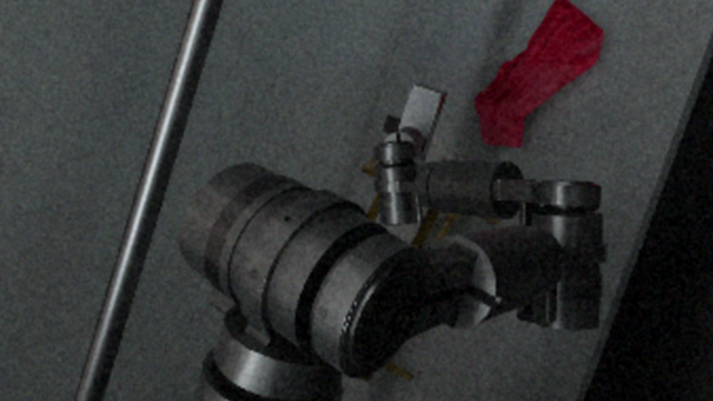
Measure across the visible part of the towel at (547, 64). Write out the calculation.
Actual size: about 31.1 cm
Edge pixels: (485, 142), (586, 17)
Apparent size = sqrt((586 - 485)^2 + (142 - 17)^2) = 161 px
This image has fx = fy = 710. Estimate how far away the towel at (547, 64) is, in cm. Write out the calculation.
Distance from the camera = focal length * actual size / apparent size = 710 * 31.1 / 161 = 137.1 cm
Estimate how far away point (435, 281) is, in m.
0.464
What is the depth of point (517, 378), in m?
1.235
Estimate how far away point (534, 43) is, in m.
1.322
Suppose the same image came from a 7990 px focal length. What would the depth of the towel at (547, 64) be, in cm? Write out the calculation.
Distance from the camera = focal length * actual size / apparent size = 7990 * 31.1 / 161 = 1543.4 cm
